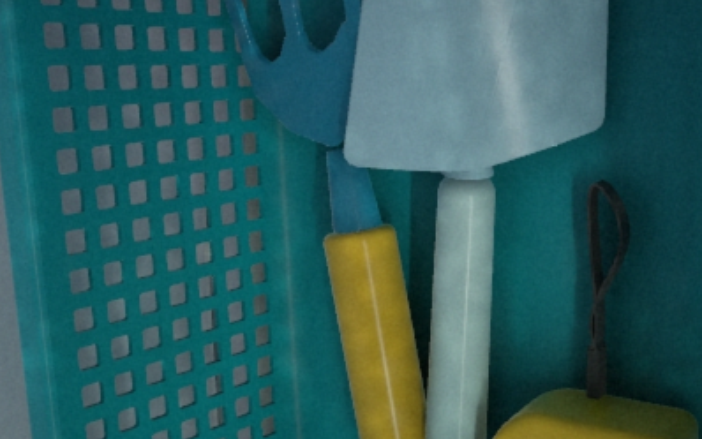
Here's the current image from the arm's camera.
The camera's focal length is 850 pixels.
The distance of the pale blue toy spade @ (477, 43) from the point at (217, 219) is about 11.9 cm.
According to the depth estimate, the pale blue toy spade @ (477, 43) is 23.9 cm from the camera.
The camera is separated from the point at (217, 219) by 30.8 cm.
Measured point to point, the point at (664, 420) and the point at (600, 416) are 1.7 cm apart.
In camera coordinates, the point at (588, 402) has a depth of 25.8 cm.
